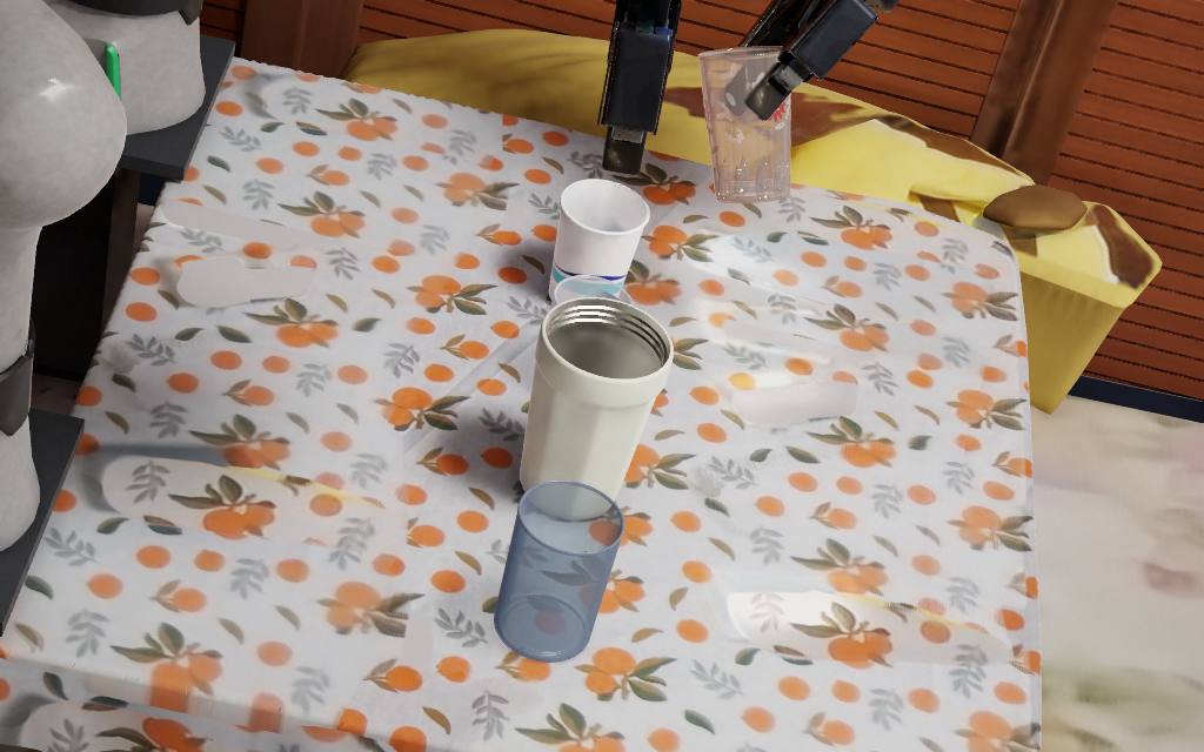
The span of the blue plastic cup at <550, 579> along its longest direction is 0.1 m.
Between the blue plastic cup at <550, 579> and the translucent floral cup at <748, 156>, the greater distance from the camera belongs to the translucent floral cup.
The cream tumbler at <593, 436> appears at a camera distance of 1.5 m.
